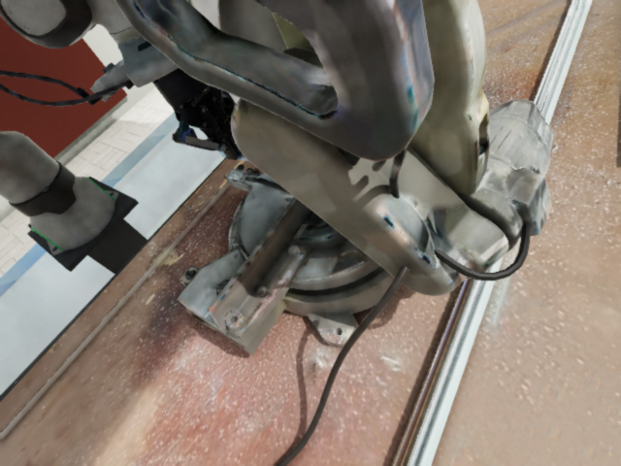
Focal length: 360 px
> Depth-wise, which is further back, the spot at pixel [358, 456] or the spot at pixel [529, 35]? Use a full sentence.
Of the spot at pixel [358, 456] and the spot at pixel [529, 35], the one sitting further away is the spot at pixel [529, 35].
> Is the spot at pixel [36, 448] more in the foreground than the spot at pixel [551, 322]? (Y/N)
N
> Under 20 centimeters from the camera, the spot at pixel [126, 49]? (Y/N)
N
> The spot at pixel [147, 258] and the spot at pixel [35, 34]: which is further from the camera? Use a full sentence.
For the spot at pixel [147, 258] versus the spot at pixel [35, 34], the deeper object is the spot at pixel [147, 258].
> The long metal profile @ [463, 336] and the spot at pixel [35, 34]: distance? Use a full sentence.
The distance from the long metal profile @ [463, 336] to the spot at pixel [35, 34] is 59.6 centimeters.
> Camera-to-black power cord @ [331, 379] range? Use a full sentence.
From where the picture was taken, the black power cord @ [331, 379] is about 37.6 centimeters away.
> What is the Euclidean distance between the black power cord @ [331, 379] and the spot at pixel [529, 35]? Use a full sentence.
The distance separating the black power cord @ [331, 379] and the spot at pixel [529, 35] is roughly 77.9 centimeters.
